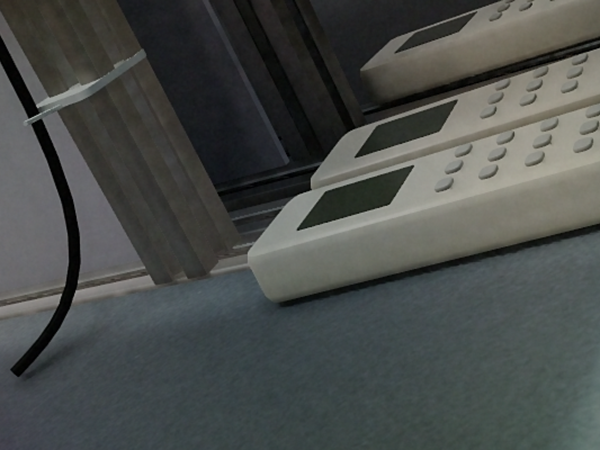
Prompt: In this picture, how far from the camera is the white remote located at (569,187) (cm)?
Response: Approx. 30.7 cm.

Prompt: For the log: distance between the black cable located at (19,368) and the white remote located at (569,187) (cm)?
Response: Approx. 22.5 cm.

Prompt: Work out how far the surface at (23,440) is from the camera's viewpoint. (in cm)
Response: Approx. 36.8 cm.

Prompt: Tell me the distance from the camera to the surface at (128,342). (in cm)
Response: Approx. 40.4 cm.

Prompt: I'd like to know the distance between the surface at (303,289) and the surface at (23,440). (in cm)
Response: Approx. 10.8 cm.

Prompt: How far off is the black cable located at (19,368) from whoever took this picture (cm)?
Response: Approx. 41.8 cm.

